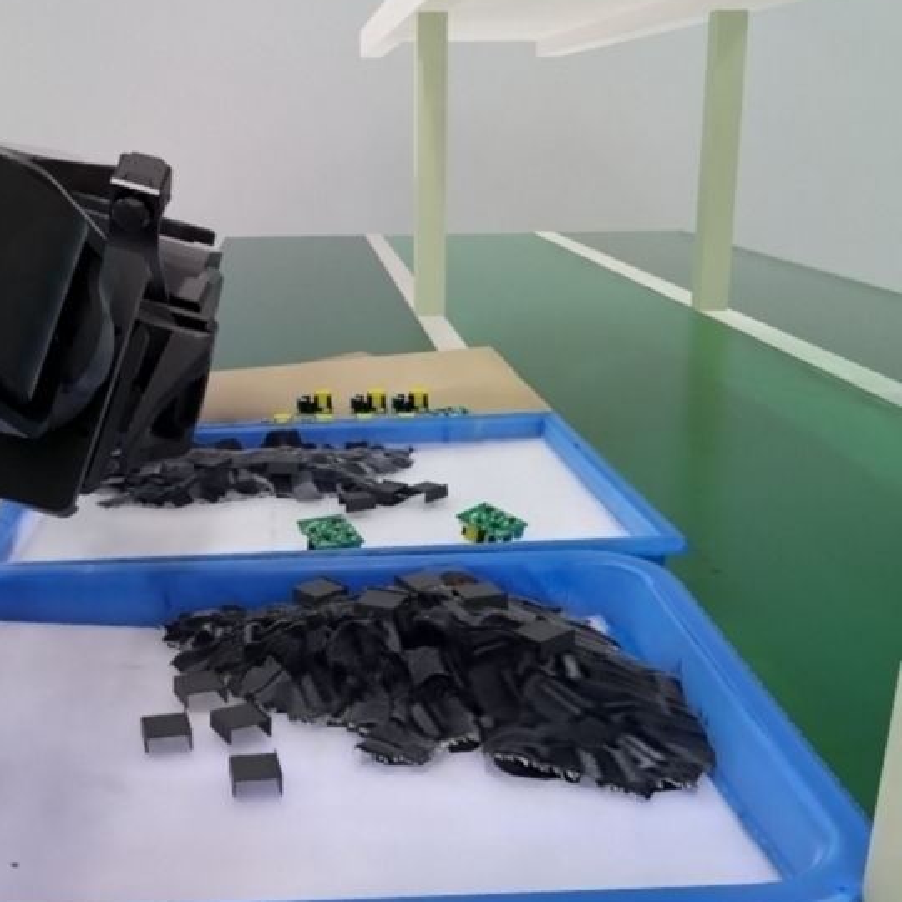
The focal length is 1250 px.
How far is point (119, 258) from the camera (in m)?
0.465
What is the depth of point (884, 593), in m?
0.764
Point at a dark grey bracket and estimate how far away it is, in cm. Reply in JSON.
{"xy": [241, 720], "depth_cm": 57.0}
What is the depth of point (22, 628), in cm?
68.0
